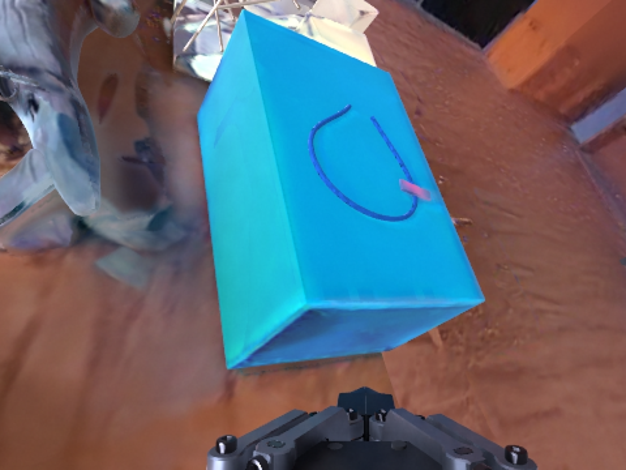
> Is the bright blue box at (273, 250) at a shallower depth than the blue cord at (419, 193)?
Yes.
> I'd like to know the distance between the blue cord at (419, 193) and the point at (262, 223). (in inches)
~6.9in
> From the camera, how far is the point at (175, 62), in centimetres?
Maybe 57.0cm.
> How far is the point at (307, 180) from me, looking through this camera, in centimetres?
About 36.0cm.
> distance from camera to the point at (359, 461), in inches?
About 4.6in from the camera.
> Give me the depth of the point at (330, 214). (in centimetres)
Its depth is about 35.3cm.
